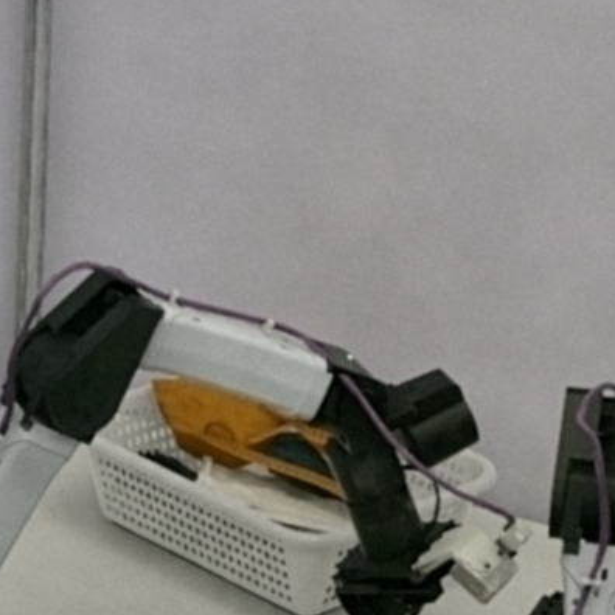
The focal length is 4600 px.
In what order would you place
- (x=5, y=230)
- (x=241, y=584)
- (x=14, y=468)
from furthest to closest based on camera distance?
(x=5, y=230) > (x=241, y=584) > (x=14, y=468)

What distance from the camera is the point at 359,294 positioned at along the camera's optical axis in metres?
4.395

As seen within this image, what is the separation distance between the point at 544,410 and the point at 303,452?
0.235 metres

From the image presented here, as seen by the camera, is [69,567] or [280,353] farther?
[69,567]

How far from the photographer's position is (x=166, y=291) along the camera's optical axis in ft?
14.731

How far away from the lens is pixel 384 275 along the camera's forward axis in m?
4.376

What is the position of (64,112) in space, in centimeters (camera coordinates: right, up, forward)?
(-23.6, 19.0, 447.6)

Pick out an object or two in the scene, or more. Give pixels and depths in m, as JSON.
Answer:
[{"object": "white plastic basket", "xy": [312, 584], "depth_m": 4.130}]

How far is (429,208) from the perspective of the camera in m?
4.331

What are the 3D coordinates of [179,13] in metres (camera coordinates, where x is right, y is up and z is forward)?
(-0.122, 0.280, 4.382)

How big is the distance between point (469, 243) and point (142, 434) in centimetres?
36.0

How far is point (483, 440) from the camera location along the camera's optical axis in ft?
14.392

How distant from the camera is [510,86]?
4.251 m

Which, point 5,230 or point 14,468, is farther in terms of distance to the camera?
point 5,230

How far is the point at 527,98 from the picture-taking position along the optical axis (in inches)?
167.22

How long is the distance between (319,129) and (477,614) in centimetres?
49.6

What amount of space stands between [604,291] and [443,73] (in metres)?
0.252

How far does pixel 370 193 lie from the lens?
14.284ft
